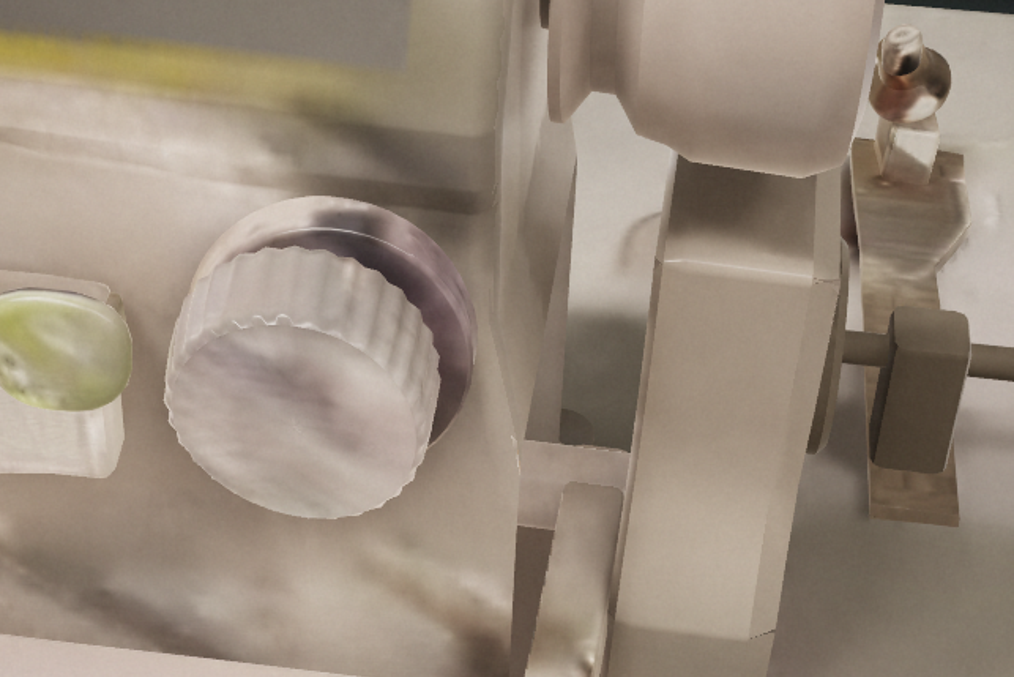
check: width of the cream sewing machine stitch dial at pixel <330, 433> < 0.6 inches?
No
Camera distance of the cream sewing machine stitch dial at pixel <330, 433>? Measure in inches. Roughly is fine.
12 inches
